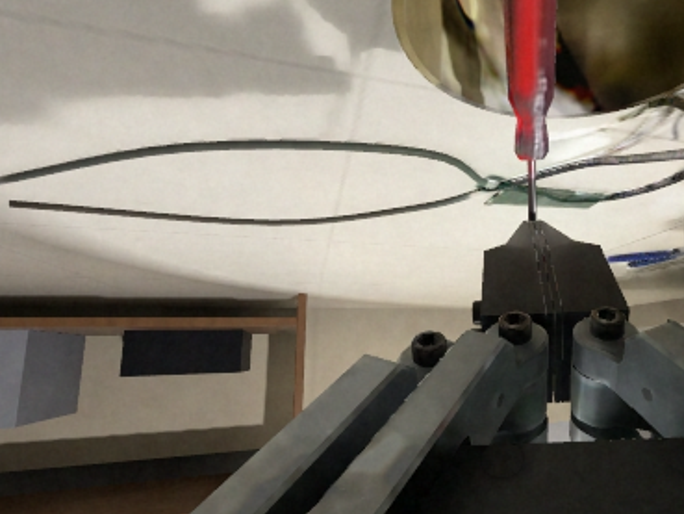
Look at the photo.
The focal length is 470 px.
The distance between the lens and the spot at (260, 409) is 1.48 m.
From the spot at (677, 67) to the spot at (191, 218) it is 0.49 m.
Checking the spot at (282, 414) against the spot at (677, 67), the farther from the camera turns out to be the spot at (282, 414).
Looking through the camera, the spot at (191, 218) is about 0.54 m away.
